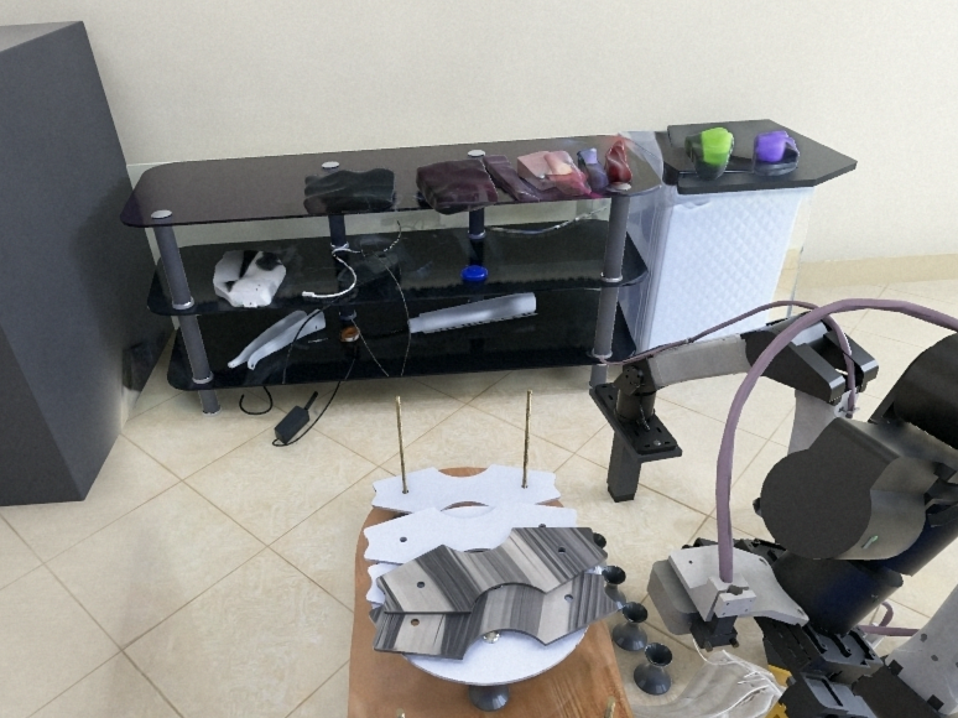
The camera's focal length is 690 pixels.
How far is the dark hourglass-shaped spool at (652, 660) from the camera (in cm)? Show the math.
Actual span ≈ 7.6 cm
Edges: (652, 642), (652, 695)
Apparent span = 695 - 642 = 53 px
Distance from the camera = focal length × actual span / apparent span = 690 × 7.6 / 53 = 98.9 cm
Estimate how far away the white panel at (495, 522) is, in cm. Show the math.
Actual span ≈ 29.2 cm
Edges: (369, 544), (574, 509)
Apparent span = √((574 - 369)² + (544 - 509)²) = 208 px
Distance from the camera = focal length × actual span / apparent span = 690 × 29.2 / 208 = 96.9 cm
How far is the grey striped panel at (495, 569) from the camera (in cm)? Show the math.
Actual span ≈ 28.8 cm
Edges: (385, 596), (597, 545)
Apparent span = √((597 - 385)² + (596 - 545)²) = 218 px
Distance from the camera = focal length × actual span / apparent span = 690 × 28.8 / 218 = 91.2 cm
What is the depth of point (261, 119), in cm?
165.2
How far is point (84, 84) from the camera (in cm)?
150.1
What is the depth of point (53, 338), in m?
1.316
